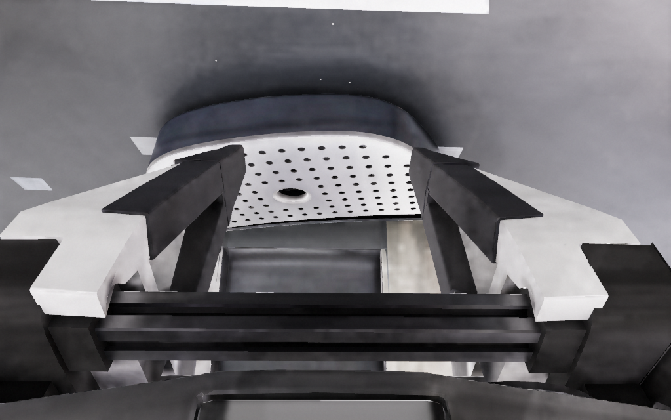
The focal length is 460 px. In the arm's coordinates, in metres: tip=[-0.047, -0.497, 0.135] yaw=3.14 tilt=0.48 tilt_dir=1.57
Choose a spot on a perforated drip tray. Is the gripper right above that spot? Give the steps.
Perforated drip tray: at (398, 158)
Where the gripper would land: (329, 38)
Gap right in the picture ≈ 0.032 m
Gap up in the picture ≈ -0.042 m
Picture right, in the arm's axes = (cos(yaw), sin(yaw)) = (cos(3.14), sin(3.14)) = (-1.000, 0.002)
Picture up, in the arm's axes = (-sin(yaw), cos(yaw)) = (-0.002, -1.000)
Move = gap right * picture right + gap up * picture up = 0.032 * (-1.000, 0.002) + (-0.042) * (-0.002, -1.000) = (-0.032, 0.042) m
New position = tip + move = (-0.047, -0.497) + (-0.032, 0.042) = (-0.079, -0.455) m
Distance to move = sqrt((-0.032)^2 + 0.042^2) = 0.053 m
Lined up (within 0.02 m)? 0.053 >= 0.02, so no
